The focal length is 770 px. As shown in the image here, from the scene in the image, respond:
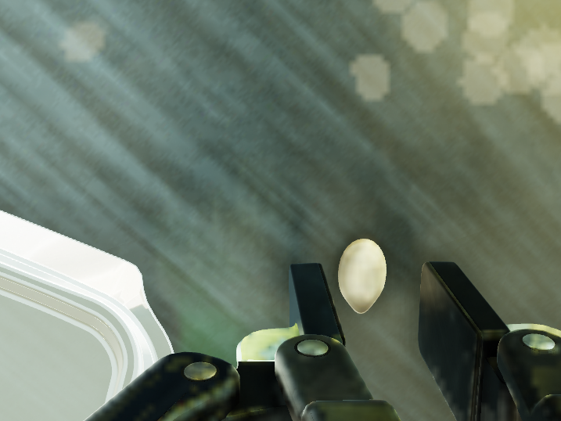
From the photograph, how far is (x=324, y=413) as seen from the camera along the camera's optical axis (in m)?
0.10

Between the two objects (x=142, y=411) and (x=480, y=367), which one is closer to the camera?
(x=142, y=411)

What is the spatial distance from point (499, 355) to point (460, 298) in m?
0.02

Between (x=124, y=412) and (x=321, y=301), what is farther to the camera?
(x=321, y=301)

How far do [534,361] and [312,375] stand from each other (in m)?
0.03

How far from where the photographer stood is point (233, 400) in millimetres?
115

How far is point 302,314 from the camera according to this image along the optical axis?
0.14 m

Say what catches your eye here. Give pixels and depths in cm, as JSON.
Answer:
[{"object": "cream seed", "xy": [361, 266], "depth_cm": 18.0}]

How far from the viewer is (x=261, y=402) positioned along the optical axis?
0.387 feet

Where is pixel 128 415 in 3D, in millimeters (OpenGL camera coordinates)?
(-21, -28, -105)

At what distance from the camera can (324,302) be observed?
14.6 cm

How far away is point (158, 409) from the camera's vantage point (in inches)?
4.20

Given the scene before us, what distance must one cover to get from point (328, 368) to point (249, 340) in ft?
0.08

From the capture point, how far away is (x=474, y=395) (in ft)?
0.45

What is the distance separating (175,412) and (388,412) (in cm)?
3.0

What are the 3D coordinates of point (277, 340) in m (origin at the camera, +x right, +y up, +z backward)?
(-0.001, -0.023, -0.137)

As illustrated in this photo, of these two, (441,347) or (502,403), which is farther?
(441,347)

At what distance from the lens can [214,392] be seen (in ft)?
0.37
